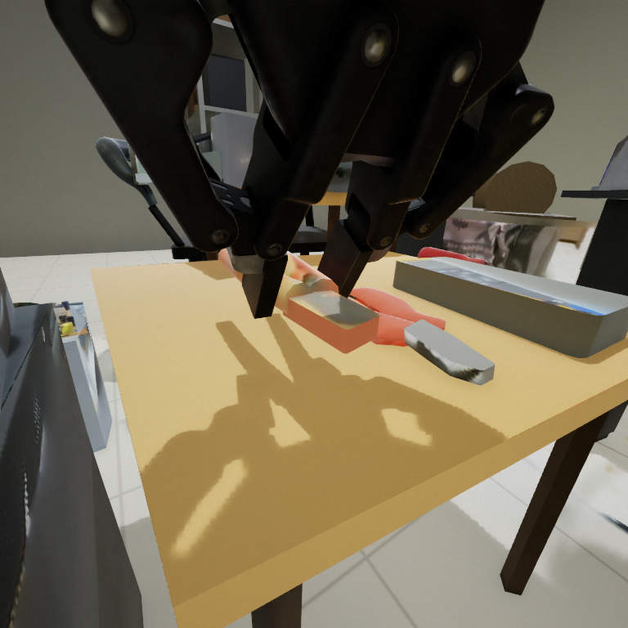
1. what is distance of the grey rectangular box near (520,306) to the camera
[cm] Reply in plain English.
The depth of the grey rectangular box near (520,306) is 20.8 cm.
2. distance from camera to the surface at (315,295) in cm? Reply in plain English.
From the viewpoint of this photo, the surface at (315,295) is 13.1 cm away.
3. At what distance from the camera does the surface at (464,406) appear in cm? Reply in plain English.
The surface at (464,406) has a depth from the camera of 13.7 cm.
4. How much distance separates the camera from the surface at (437,220) in cm? Reply in plain English.
The surface at (437,220) appears at a camera distance of 12.5 cm.
5. How far is the surface at (159,119) from me, looking through this camera in cm? Reply in plain English.
The photo places the surface at (159,119) at a depth of 6.0 cm.
